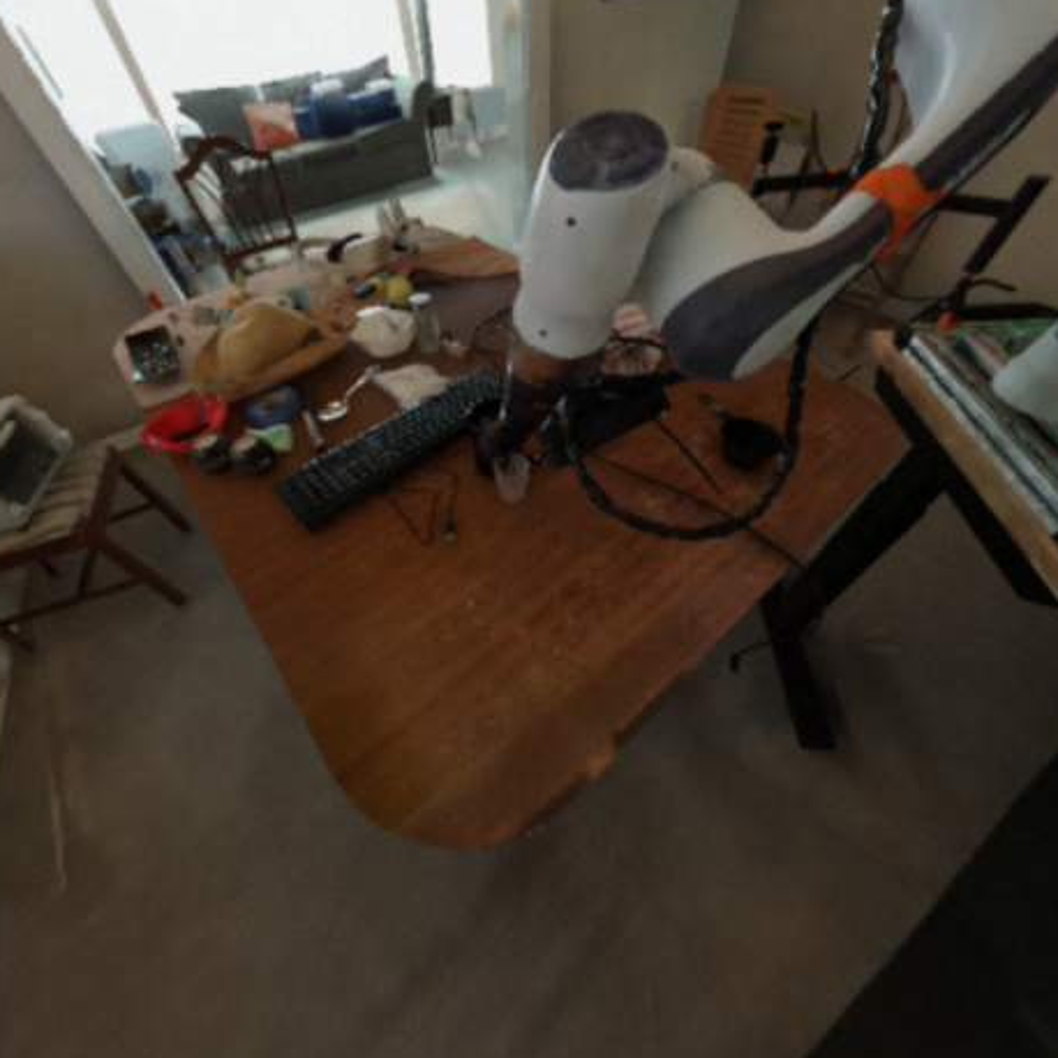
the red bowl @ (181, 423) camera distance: 830 mm
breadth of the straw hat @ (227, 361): 169 mm
